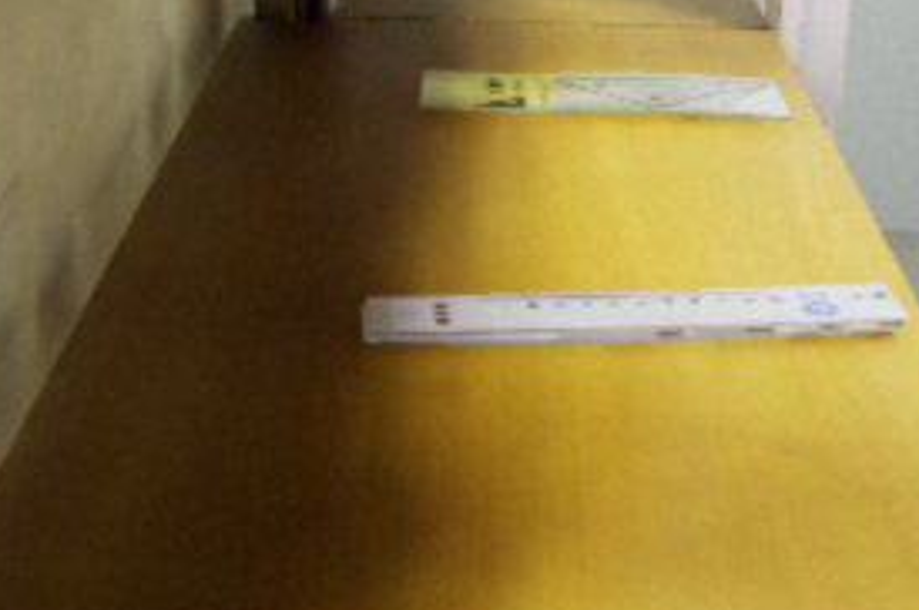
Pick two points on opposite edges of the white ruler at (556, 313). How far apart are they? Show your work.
Actual span ≈ 19.4 cm
Opposite edges: (369, 318), (898, 304)
Span in pixels = √((898 − 369)² + (318 − 304)²) = 529 px
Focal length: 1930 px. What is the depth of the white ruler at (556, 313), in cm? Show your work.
Distance from the camera = focal length × actual span ÷ span in pixels = 1930 × 19.4 ÷ 529 = 70.8 cm
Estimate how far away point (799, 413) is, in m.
0.640
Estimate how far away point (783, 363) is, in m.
0.679
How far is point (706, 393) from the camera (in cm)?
65.2
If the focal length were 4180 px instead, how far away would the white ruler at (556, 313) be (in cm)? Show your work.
Distance from the camera = focal length × actual span ÷ span in pixels = 4180 × 19.4 ÷ 529 = 153.3 cm
